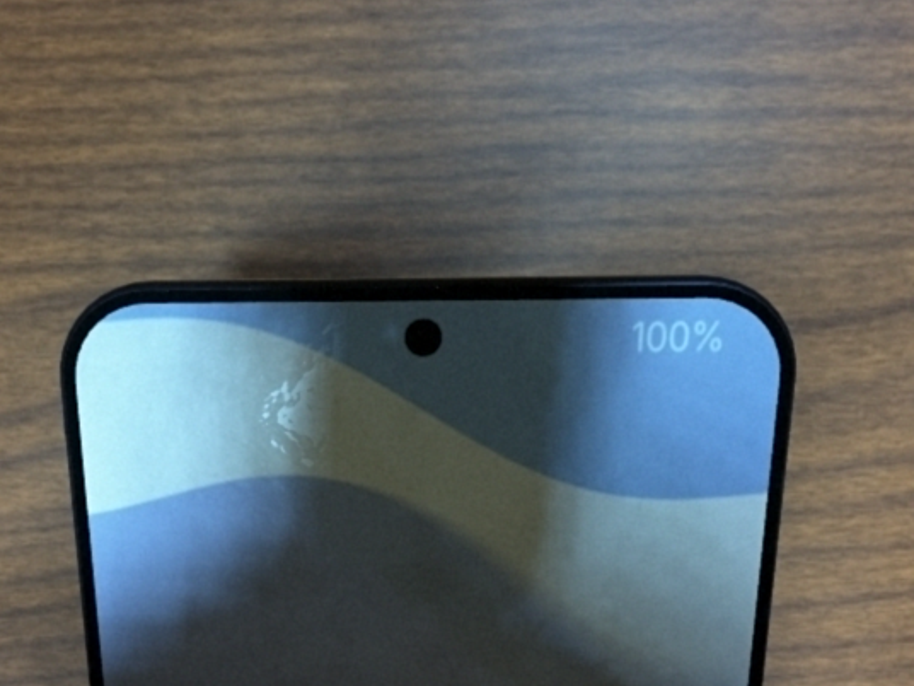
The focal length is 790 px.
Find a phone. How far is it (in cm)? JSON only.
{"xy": [411, 639], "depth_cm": 8.6}
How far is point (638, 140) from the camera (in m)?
0.14
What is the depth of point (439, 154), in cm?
14.0
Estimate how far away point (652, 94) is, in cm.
13.7
